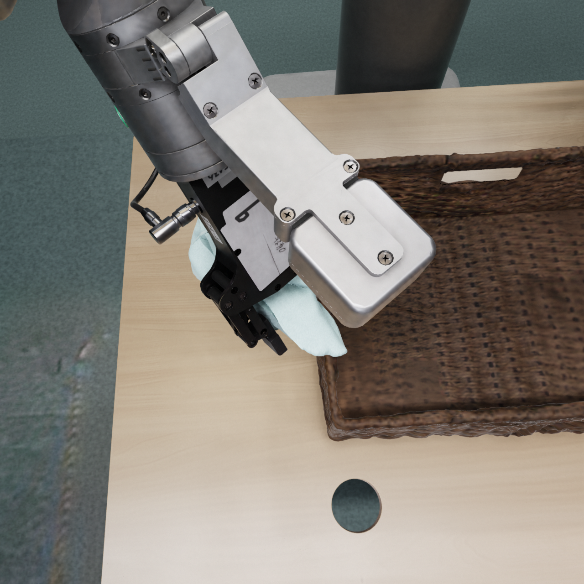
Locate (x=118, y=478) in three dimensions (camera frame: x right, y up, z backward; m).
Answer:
(-0.178, -0.191, -0.510)

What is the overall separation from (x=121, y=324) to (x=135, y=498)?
0.19 meters

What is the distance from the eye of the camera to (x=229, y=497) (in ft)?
1.64

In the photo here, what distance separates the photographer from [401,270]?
0.578 feet

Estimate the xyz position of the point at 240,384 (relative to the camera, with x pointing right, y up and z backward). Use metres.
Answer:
(-0.056, -0.100, -0.541)

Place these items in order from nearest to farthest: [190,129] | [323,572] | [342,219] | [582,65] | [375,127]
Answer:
[342,219] < [190,129] < [323,572] < [375,127] < [582,65]

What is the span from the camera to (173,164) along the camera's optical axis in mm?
233

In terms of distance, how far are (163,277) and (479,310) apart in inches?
14.39

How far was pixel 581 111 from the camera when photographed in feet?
2.17

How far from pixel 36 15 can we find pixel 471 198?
1642 millimetres

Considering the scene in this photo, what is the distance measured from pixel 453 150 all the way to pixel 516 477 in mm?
395

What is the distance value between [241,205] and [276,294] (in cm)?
8.0

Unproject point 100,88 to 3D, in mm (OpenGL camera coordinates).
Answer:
(-568, 601, -1475)

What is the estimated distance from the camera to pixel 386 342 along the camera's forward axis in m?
0.55

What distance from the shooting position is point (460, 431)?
0.48m

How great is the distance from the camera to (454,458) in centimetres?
50.9

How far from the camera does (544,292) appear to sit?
563mm

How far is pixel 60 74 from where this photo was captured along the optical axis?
149.8 cm

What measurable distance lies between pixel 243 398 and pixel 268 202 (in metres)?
0.38

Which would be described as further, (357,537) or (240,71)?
(357,537)

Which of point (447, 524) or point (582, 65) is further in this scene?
point (582, 65)

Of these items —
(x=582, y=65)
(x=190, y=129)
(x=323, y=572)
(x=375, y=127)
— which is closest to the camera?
(x=190, y=129)

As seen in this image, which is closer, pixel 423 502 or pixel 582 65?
pixel 423 502
